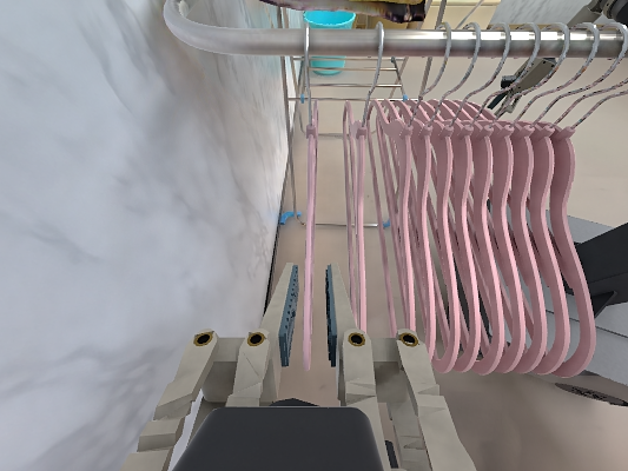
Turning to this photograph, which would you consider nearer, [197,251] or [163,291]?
[163,291]

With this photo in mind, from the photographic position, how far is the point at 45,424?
19.3cm

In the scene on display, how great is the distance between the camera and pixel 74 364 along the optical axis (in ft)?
0.704

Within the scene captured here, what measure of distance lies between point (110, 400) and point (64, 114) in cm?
29.0

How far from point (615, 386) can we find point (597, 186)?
117.9 centimetres

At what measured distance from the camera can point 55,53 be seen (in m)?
0.194

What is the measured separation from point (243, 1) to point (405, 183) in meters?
0.720

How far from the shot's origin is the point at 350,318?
95 millimetres

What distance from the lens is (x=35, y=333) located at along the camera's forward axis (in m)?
0.186

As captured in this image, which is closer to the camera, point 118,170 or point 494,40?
point 494,40

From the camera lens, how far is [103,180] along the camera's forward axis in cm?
23.6

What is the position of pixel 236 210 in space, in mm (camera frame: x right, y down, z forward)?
(-196, -64, 575)

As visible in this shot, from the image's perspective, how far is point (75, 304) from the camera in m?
0.214

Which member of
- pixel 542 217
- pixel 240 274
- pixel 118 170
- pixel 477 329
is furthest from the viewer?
pixel 240 274

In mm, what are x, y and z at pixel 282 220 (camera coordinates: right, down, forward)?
(-148, -69, 1066)

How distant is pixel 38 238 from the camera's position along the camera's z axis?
0.186 meters

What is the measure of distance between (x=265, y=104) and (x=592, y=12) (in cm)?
85.9
